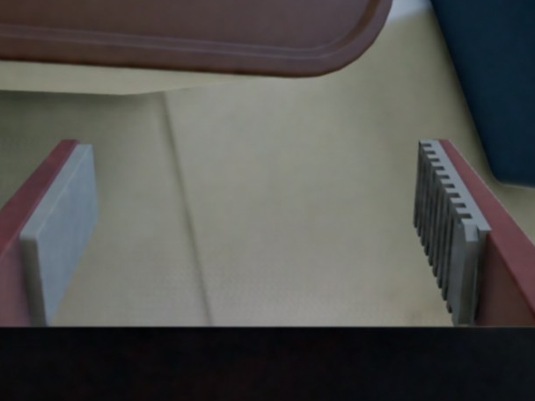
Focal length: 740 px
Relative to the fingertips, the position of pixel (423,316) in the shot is lower.
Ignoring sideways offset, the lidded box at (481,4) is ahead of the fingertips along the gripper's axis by 28cm.
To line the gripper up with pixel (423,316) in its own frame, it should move 10cm to the right and 19cm down.
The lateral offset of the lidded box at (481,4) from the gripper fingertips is 13cm to the right.
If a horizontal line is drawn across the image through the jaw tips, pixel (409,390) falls below it.
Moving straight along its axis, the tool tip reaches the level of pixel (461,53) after 29cm.
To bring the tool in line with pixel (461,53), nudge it right.
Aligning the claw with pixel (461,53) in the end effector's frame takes 12cm to the right and 5cm down.
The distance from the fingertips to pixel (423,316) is 31cm.
